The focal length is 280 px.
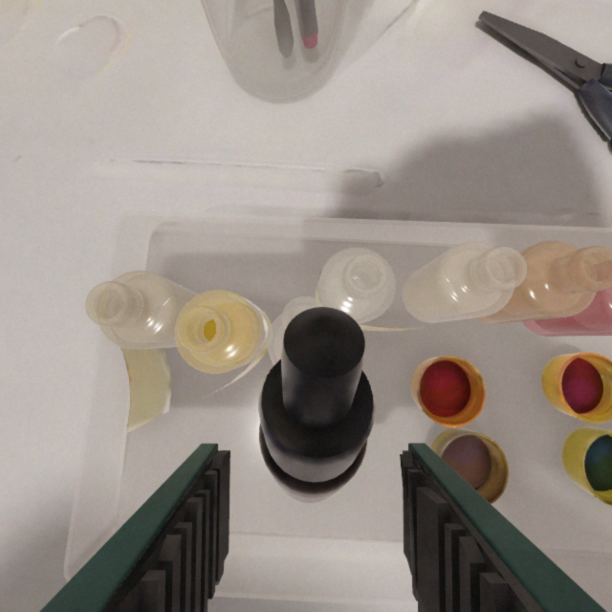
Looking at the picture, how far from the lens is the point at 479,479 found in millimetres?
110

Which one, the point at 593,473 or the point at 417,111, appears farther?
the point at 417,111

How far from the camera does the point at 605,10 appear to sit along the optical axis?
0.477 feet

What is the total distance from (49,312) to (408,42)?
0.218 metres

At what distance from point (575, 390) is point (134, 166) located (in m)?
0.219

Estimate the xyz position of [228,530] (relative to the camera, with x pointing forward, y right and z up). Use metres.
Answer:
(0.063, -0.018, -0.051)

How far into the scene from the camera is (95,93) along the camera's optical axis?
138 mm

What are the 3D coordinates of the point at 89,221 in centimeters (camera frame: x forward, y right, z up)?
(13.0, -10.1, 3.9)

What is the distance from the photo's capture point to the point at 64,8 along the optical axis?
14.5cm

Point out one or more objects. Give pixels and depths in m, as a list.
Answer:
- yellow cap [584, 385]: 0.115 m
- labelled clear bottle [122, 312]: 0.073 m
- small milky white bottle [461, 294]: 0.086 m
- small clear bottle [353, 293]: 0.079 m
- black handled scissors [584, 72]: 0.134 m

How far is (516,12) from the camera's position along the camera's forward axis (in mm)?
145

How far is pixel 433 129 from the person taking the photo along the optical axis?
0.447 ft

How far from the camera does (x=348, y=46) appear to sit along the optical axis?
0.466 feet

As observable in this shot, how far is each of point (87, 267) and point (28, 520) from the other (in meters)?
0.107

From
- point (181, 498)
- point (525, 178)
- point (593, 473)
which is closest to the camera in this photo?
point (181, 498)

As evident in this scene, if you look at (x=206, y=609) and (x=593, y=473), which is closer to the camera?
(x=206, y=609)

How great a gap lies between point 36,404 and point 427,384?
0.166 m

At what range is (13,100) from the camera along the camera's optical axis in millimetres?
138
